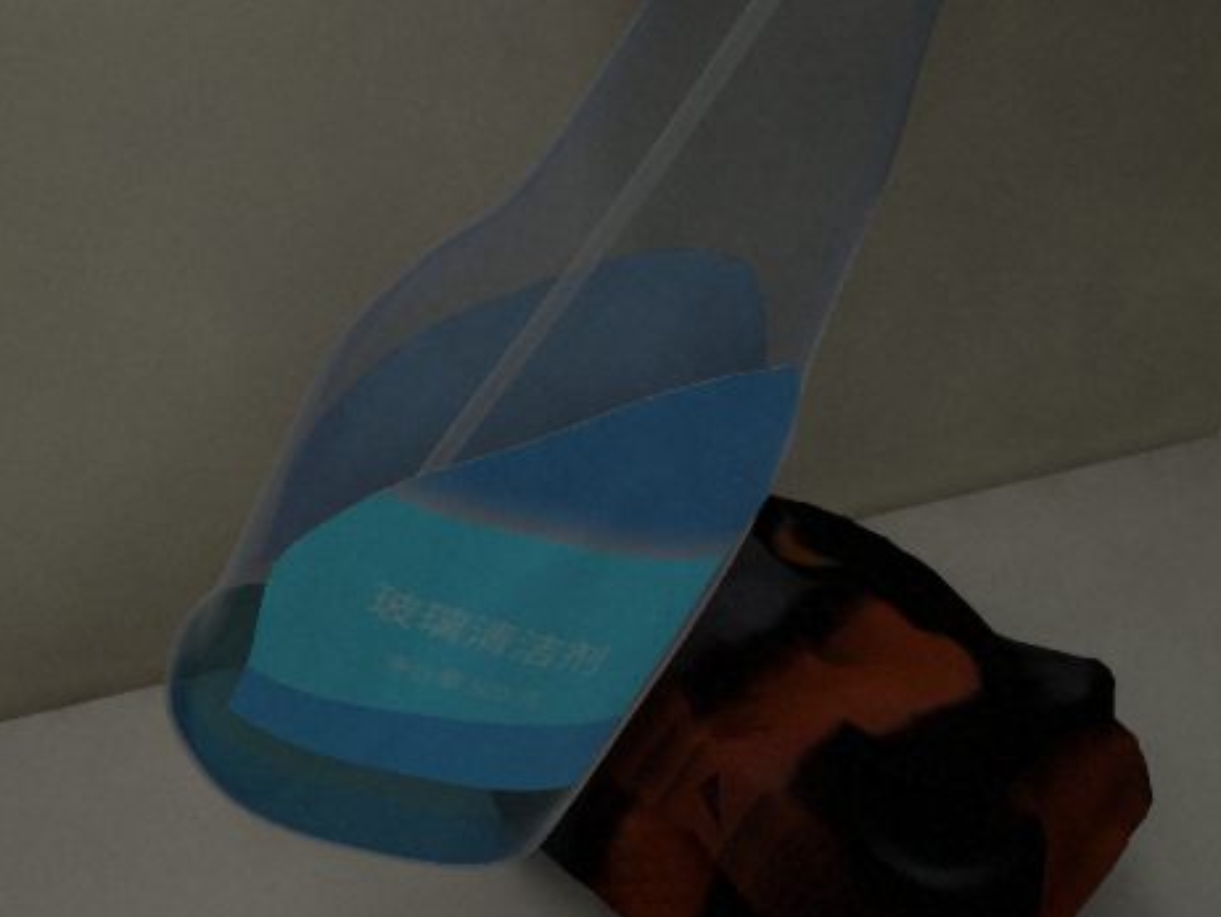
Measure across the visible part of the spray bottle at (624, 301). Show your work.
True size ~ 6.0 cm
Edge pixels: (475, 219), (800, 399)
Apparent size = sqrt((800 - 475)**2 + (399 - 219)**2) = 372 px
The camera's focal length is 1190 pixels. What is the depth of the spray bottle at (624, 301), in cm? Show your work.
Depth = focal length * true size / apparent size = 1190 * 6.0 / 372 = 19.2 cm
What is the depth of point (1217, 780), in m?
0.33
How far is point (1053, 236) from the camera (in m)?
0.39
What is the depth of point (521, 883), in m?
0.31
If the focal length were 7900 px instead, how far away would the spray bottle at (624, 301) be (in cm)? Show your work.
Depth = focal length * true size / apparent size = 7900 * 6.0 / 372 = 127.4 cm
